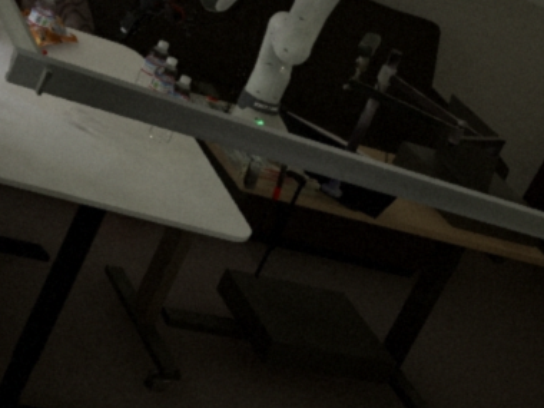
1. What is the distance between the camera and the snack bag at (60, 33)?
4.17 m
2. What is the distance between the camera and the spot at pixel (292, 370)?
4.64 m
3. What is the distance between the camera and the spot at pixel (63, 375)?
3.96 m
